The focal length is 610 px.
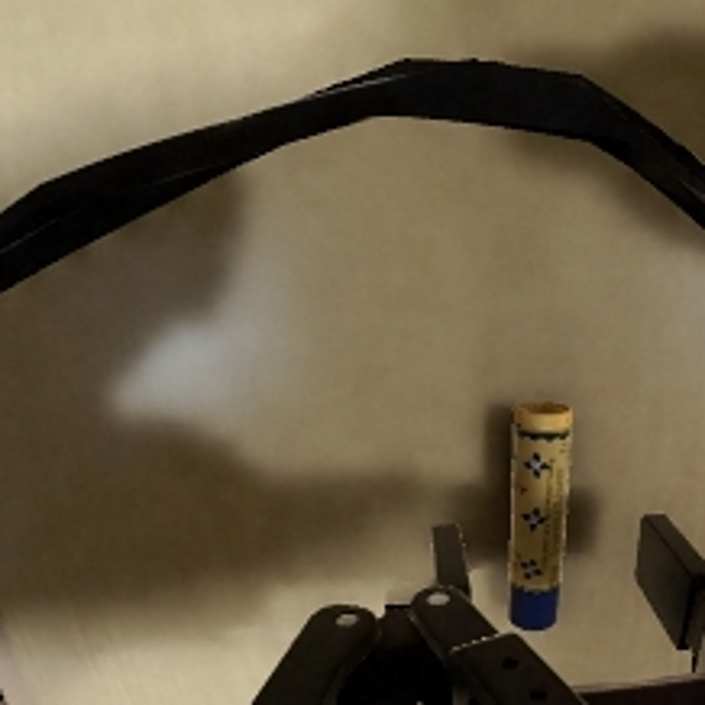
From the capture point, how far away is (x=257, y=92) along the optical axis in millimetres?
162

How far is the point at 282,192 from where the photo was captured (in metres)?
0.165

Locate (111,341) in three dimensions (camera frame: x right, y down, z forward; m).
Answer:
(-0.073, -0.007, 0.176)

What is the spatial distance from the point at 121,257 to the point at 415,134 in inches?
3.51

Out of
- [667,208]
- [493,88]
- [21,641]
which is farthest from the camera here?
[21,641]

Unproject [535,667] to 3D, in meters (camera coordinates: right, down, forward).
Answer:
(0.028, 0.047, 0.080)

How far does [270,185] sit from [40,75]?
8.9 cm

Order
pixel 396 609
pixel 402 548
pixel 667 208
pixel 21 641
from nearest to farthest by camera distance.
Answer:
1. pixel 396 609
2. pixel 667 208
3. pixel 402 548
4. pixel 21 641

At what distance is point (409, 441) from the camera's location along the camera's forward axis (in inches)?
6.77

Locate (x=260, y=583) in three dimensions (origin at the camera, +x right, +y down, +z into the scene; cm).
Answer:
(-3.1, 7.3, 18.4)

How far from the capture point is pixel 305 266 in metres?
0.168

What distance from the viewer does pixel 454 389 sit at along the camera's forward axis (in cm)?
16.9

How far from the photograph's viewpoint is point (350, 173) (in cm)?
16.3

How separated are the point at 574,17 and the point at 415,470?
0.464 feet

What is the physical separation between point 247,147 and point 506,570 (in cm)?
15.2

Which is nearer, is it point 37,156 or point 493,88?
point 493,88

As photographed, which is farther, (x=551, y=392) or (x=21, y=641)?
(x=21, y=641)

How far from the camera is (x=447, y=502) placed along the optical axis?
0.173 m

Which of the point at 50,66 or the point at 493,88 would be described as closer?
the point at 493,88

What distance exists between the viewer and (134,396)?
0.584 feet

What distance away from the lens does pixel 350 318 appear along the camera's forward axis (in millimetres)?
169

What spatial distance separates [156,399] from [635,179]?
151mm

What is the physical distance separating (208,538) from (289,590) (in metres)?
0.031
